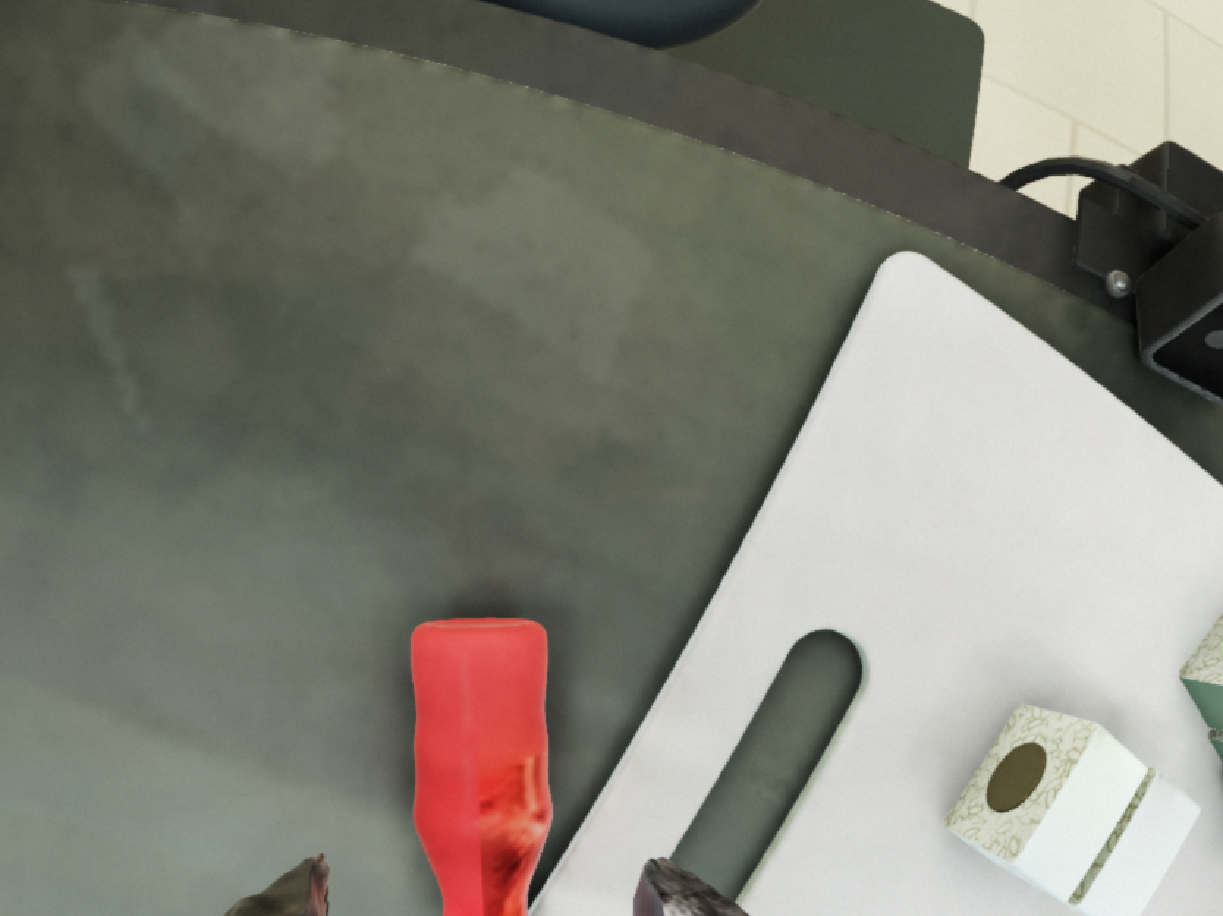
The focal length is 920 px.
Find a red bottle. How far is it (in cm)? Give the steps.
Position in the image: (477, 669)
Edges: (416, 785), (548, 782)
Apparent size = sqrt((548 - 416)^2 + (785 - 782)^2) = 132 px
Physical size: about 2.8 cm
Distance = focal length * physical size / apparent size = 920 * 2.8 / 132 = 19.5 cm
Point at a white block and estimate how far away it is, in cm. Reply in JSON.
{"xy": [1084, 786], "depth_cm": 16.7}
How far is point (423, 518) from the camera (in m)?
0.214
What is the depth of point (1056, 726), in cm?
18.2
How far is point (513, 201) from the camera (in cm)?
21.9
